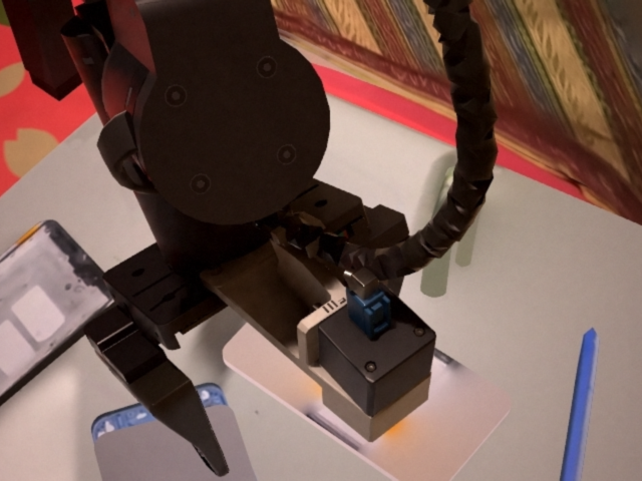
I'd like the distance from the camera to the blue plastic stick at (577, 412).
497 millimetres
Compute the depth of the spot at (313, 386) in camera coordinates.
503 millimetres
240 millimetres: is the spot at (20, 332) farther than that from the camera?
Yes
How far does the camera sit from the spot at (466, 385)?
505 millimetres
